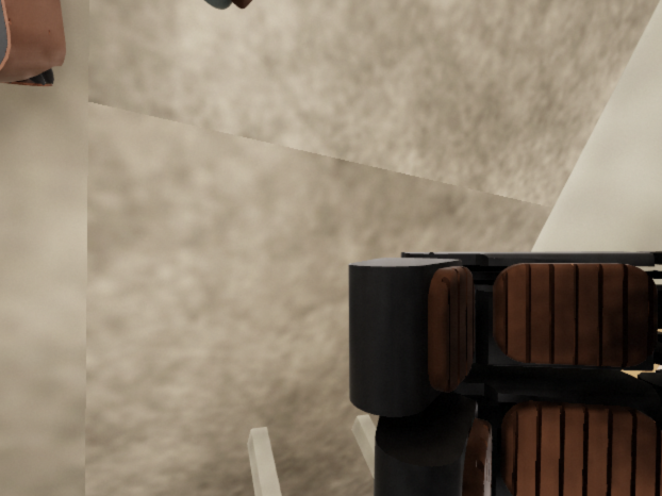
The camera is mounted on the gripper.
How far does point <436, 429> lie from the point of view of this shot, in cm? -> 4.9 cm
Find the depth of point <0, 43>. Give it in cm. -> 41.6 cm
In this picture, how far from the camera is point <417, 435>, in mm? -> 47 mm
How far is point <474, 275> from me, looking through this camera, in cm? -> 6.9 cm
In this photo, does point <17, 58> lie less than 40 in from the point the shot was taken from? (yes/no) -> yes
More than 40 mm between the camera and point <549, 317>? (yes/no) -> yes
